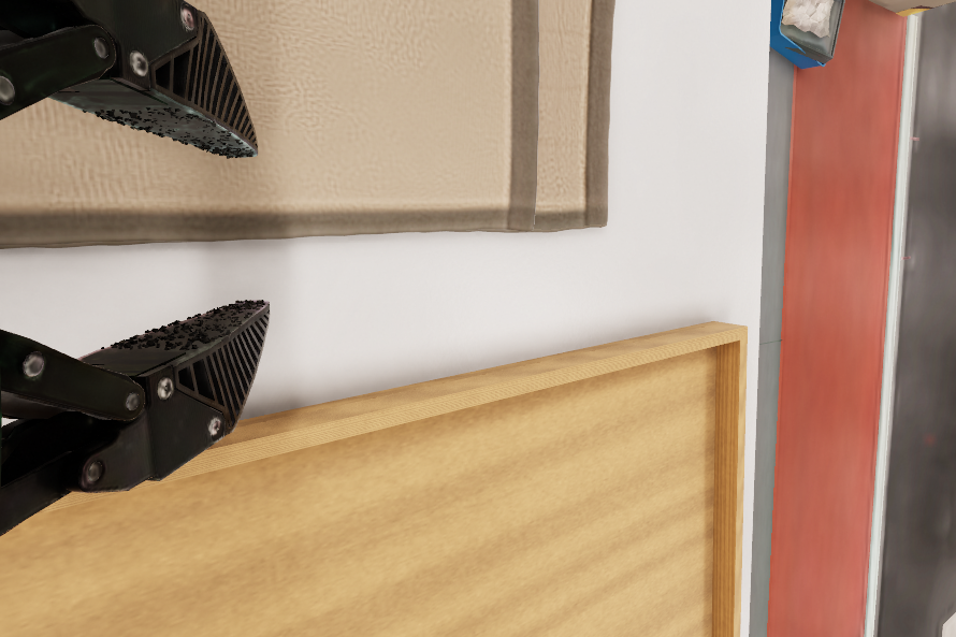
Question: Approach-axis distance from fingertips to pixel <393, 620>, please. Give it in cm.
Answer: 4.2 cm.

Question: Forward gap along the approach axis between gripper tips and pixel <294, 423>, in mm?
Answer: 9 mm.

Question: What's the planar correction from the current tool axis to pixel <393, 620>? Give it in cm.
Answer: 3.8 cm to the right; 18.3 cm down.

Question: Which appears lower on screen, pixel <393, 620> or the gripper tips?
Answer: Pixel <393, 620>.

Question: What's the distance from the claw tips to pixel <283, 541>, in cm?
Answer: 13.0 cm.

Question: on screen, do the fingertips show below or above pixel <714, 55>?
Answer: Below.

